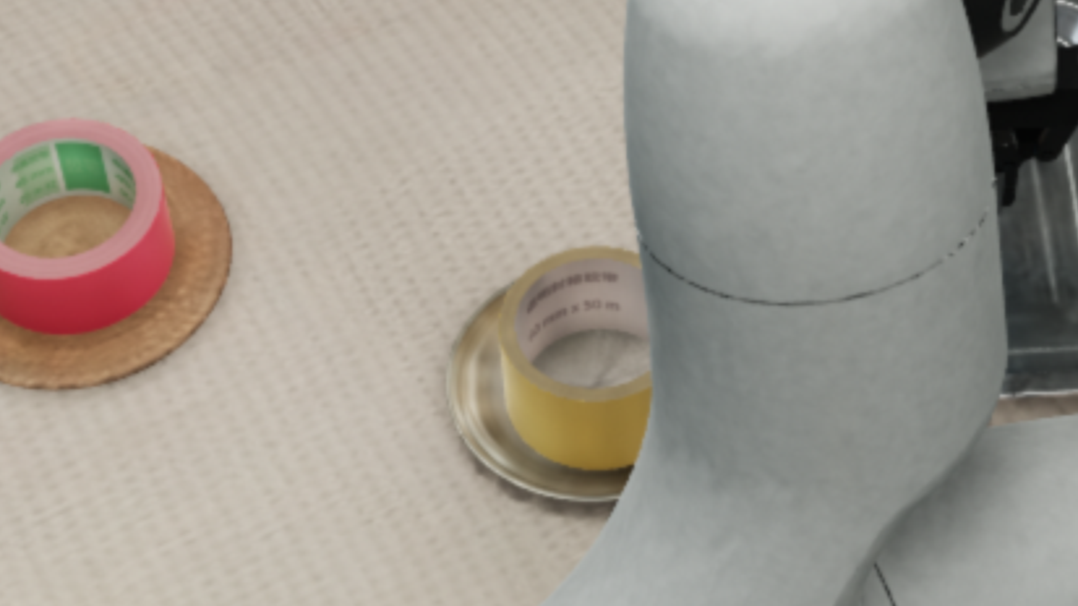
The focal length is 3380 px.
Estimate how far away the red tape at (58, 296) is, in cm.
173.7
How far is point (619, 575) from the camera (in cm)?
108.8
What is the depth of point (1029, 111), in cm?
148.5
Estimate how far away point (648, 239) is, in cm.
101.0
